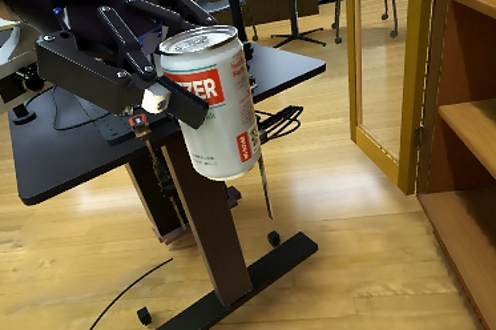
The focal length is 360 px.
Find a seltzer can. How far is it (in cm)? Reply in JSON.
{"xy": [196, 60], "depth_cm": 22.2}
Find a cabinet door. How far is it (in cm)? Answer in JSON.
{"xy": [379, 59], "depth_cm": 116.1}
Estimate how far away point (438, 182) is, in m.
1.183
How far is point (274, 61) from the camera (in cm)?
78.8
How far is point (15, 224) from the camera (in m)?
1.770
